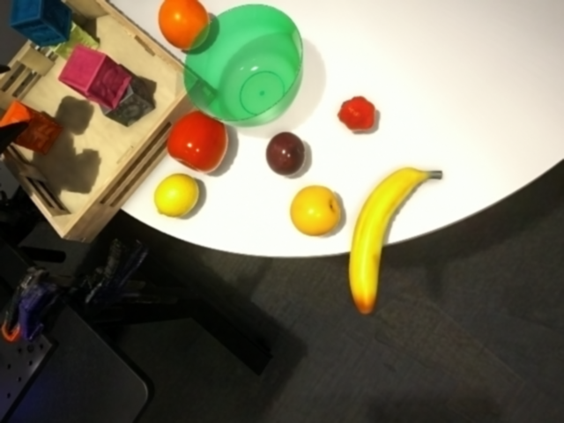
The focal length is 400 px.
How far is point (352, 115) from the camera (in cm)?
46.9
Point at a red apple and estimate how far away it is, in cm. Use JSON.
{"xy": [190, 140], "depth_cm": 49.0}
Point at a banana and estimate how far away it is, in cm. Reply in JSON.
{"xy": [380, 196], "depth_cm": 44.8}
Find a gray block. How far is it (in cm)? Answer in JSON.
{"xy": [129, 114], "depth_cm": 57.9}
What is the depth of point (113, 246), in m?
0.578
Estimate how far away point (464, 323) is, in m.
1.093
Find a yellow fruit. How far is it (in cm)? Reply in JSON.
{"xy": [314, 215], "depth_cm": 44.6}
